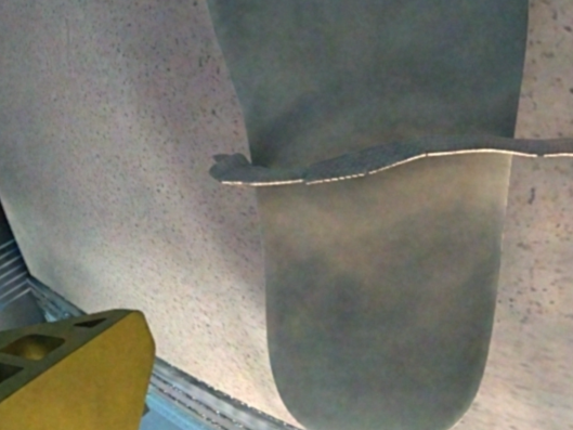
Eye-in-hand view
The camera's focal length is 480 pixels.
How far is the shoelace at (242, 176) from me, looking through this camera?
0.140 meters.
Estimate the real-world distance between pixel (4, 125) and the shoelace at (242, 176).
0.628 meters.
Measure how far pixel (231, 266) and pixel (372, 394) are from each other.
0.205 meters.
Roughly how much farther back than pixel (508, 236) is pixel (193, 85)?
0.094 meters.
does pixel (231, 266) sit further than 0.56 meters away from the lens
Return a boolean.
False
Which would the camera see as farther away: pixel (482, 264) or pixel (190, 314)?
Pixel (190, 314).
